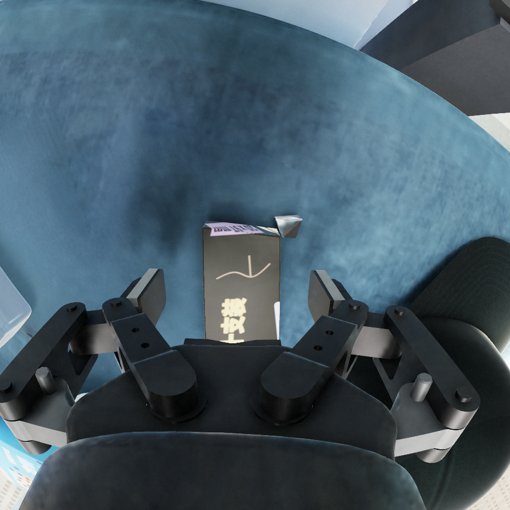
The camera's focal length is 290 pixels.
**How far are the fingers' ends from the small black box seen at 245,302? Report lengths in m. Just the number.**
0.018

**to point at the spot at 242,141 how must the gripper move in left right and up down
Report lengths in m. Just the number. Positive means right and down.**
0.003, -0.075

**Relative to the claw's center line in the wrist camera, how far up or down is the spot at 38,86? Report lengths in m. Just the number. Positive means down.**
-0.130

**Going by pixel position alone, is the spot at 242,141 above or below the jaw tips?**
Above

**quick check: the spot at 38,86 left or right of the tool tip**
left

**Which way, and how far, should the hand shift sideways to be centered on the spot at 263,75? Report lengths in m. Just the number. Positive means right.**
0.015

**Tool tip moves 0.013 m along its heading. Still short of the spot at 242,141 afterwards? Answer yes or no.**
Yes

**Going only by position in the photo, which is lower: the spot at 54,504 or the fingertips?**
The spot at 54,504

